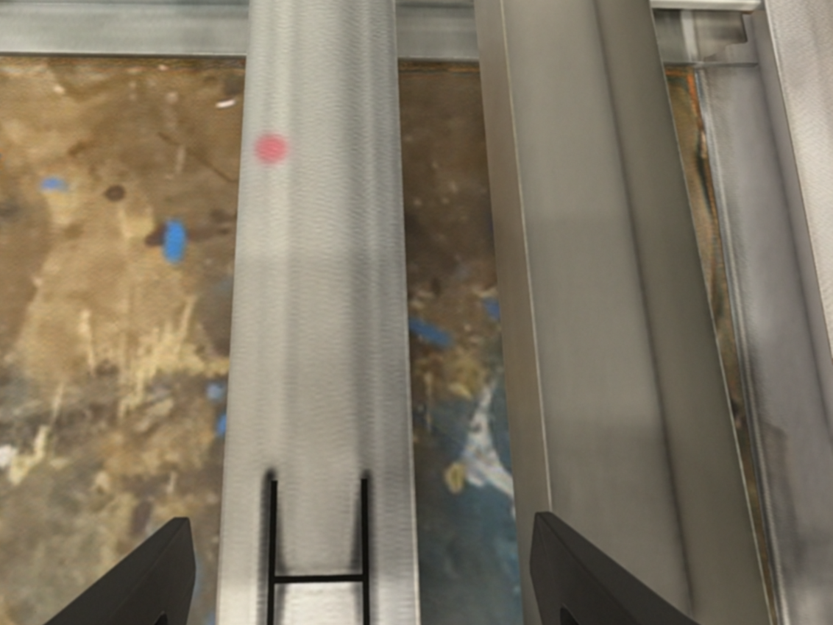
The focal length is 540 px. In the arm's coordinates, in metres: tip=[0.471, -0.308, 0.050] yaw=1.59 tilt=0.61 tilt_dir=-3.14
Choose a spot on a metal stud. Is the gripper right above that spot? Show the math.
Metal stud: at (313, 381)
Where the gripper would land: (360, 508)
Error right in the image ≈ -0.012 m
Error up in the image ≈ 0.032 m
Image right, in the arm's axes = (cos(yaw), sin(yaw)) = (cos(1.59), sin(1.59)) = (-0.019, 1.000)
Image up, in the arm's axes = (-sin(yaw), cos(yaw)) = (-1.000, -0.019)
Move = error right × image right + error up × image up = -0.012 × (-0.019, 1.000) + 0.032 × (-1.000, -0.019) = (-0.032, -0.013) m
Goal = tip + move = (0.471, -0.308) + (-0.032, -0.013) = (0.439, -0.321) m
Length of the move = √((-0.032)² + (-0.013)²) = 0.035 m
Lined up (within 0.02 m)? 0.035 ≥ 0.02, so no
